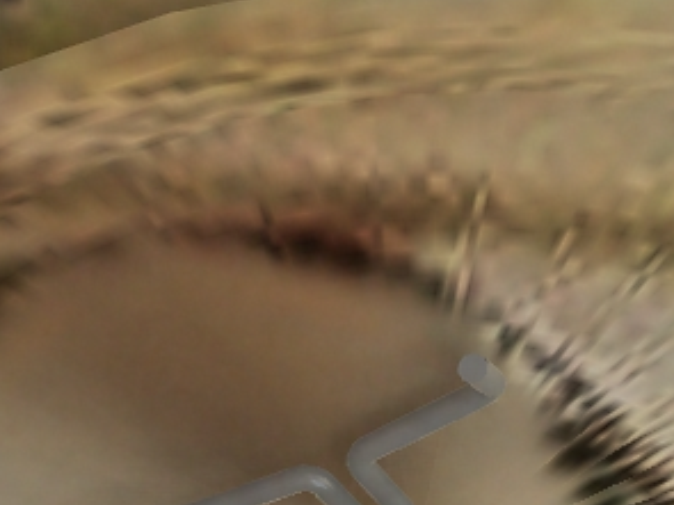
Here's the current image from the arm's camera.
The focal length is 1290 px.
Query: Please report the distance between the lens and the bent grey rod near <474, 401>. No need to be exact. Tell me briefly.
Result: Roughly 10 centimeters.
Query: Range to point <352, 115>? No need to be exact. Tell me briefly.
Result: Somewhere near 9 centimeters.
Query: i need the depth for point <10, 327>
No need to be exact. Answer in a sentence.
Result: I'd estimate 10 centimeters.
Query: Distance of point <528, 252> from the lens? No need to be exact. Tell me briefly.
Result: Close to 10 centimeters.
